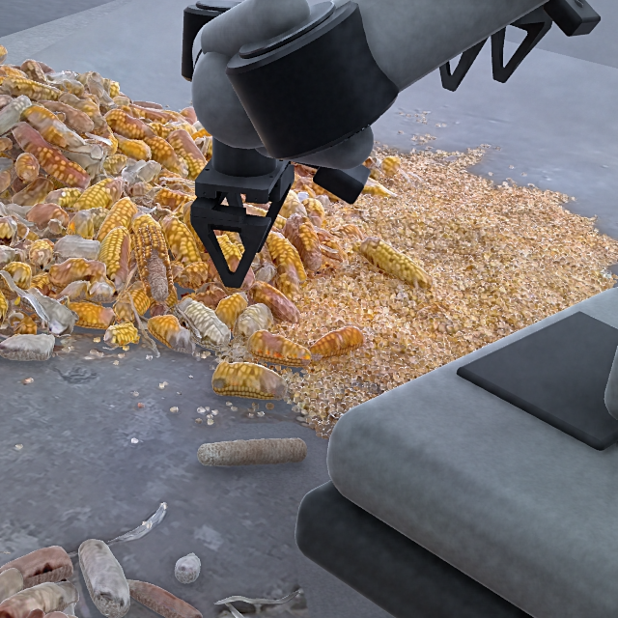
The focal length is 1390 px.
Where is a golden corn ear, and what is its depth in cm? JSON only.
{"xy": [180, 231], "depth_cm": 168.3}
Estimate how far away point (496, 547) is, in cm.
103.8
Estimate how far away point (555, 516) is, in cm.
103.1
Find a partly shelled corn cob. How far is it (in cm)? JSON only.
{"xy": [157, 255], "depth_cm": 162.1}
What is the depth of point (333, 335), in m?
1.592
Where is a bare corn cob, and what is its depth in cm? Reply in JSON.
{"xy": [294, 451], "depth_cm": 138.7}
